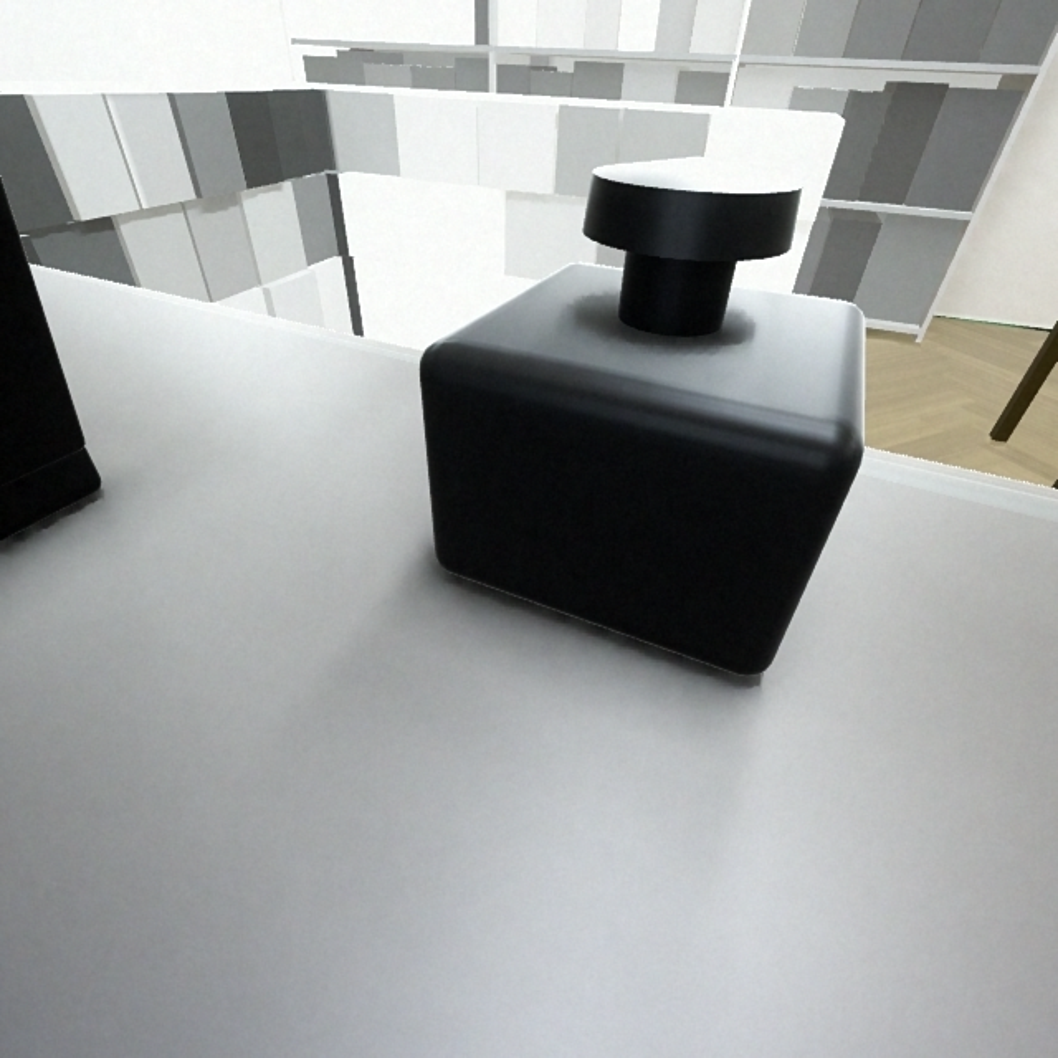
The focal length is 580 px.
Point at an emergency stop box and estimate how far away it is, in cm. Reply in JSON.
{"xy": [716, 422], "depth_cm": 9.1}
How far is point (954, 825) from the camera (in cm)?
9.8
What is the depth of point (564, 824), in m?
0.10
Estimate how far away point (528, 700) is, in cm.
11.6
